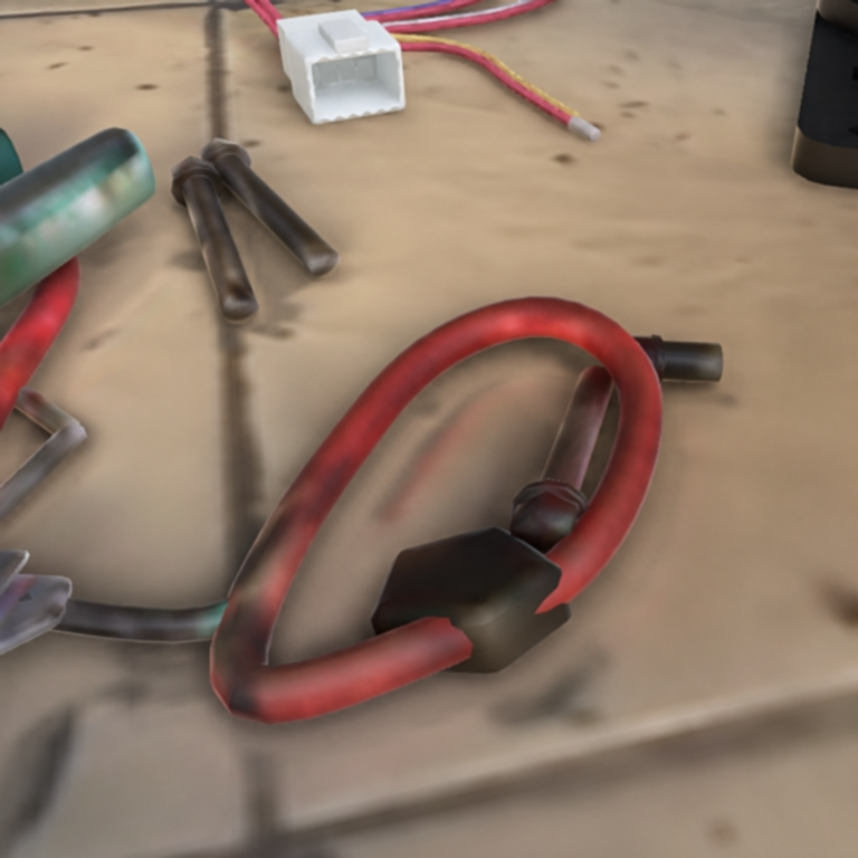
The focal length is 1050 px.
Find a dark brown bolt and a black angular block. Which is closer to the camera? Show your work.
Dark brown bolt: pixel (277, 213), depth ≈ 22.0 cm
Black angular block: pixel (475, 587), depth ≈ 13.7 cm
Comparison: 13.7 < 22.0
Closer to the camera: black angular block
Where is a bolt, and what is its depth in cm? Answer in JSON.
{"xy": [534, 512], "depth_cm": 14.5}
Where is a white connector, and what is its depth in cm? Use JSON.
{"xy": [325, 68], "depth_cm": 28.9}
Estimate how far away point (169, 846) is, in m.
0.121
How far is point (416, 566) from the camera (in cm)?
14.4
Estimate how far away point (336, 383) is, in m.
0.188
